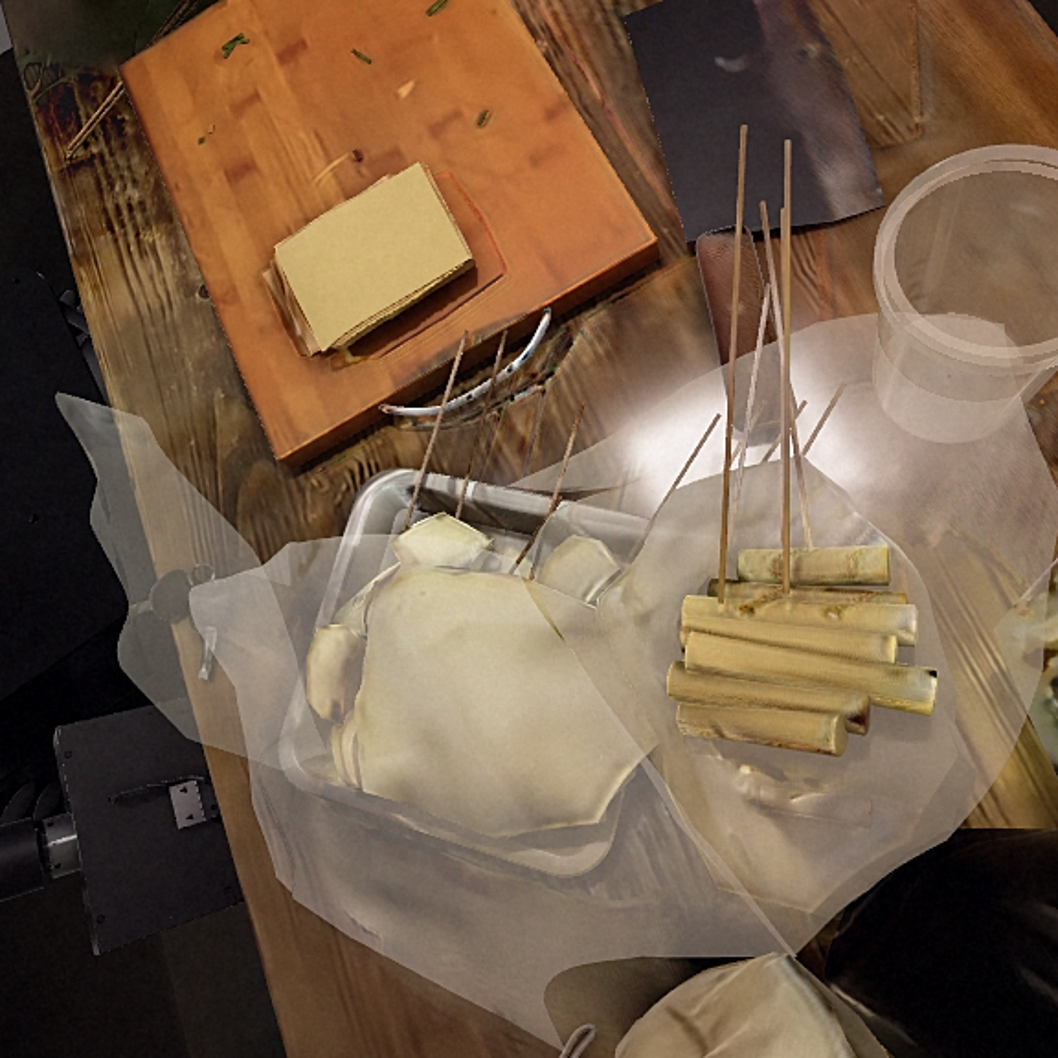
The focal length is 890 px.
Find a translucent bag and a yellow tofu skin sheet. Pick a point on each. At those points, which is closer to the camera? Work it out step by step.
Translucent bag: at (456, 792), depth: about 39.4 cm
Yellow tofu skin sheet: at (362, 243), depth: about 52.7 cm
Comparison: 39.4 < 52.7
Closer: translucent bag
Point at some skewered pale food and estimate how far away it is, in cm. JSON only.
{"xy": [441, 520], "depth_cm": 48.3}
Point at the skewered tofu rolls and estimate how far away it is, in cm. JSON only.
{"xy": [752, 669], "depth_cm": 36.8}
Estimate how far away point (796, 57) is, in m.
0.529
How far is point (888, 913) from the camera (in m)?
0.364
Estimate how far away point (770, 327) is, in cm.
47.4
